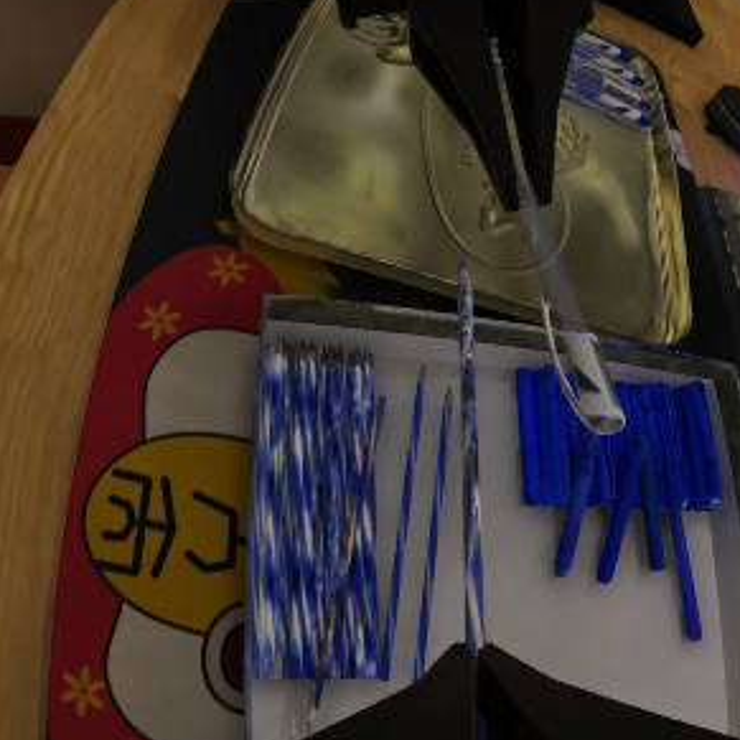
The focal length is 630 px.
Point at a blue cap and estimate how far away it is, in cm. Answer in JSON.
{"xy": [550, 497], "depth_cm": 23.4}
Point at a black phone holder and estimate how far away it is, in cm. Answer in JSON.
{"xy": [723, 118], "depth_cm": 37.4}
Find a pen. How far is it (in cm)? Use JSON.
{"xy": [586, 349], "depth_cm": 16.8}
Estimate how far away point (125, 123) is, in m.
0.24
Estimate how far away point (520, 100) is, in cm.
20.5
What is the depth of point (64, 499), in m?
0.19
